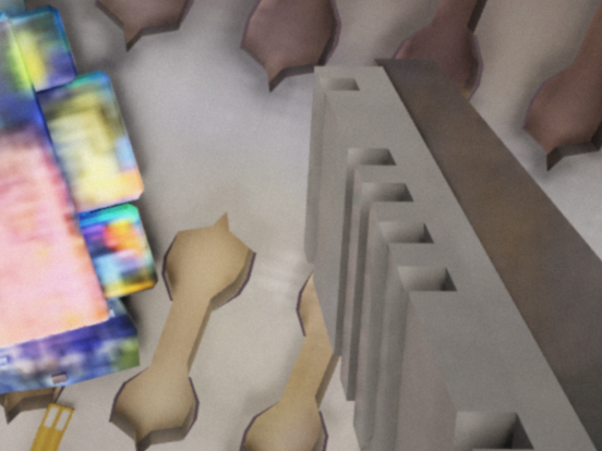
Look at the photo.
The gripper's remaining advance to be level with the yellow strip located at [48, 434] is 0.048 m.
